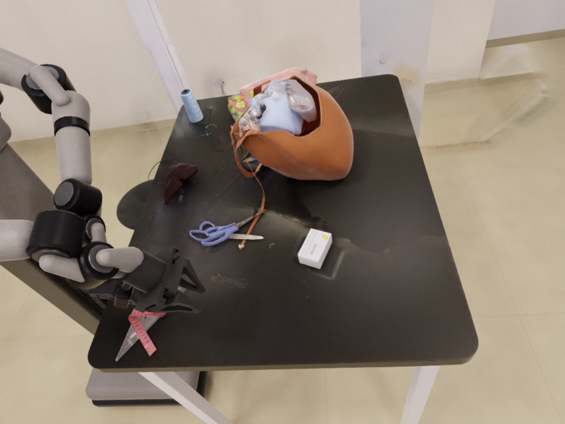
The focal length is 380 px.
In terms of distance to the camera, between pixel x=419, y=371 and the light blue thread spool seen at x=189, y=102 the larger belongs to the light blue thread spool seen at x=189, y=102.
The camera depth at the pink measuring tape seen at x=141, y=332 is 84 cm.
The z-distance from the camera to the brown leather tote bag seen at x=314, y=147 is 86 cm.
Looking through the camera, the periwinkle blue handled scissors seen at x=229, y=228 are about 97 cm away.
From the camera's viewpoint, the closer of pixel x=15, y=363 and pixel x=486, y=342 is pixel x=486, y=342.
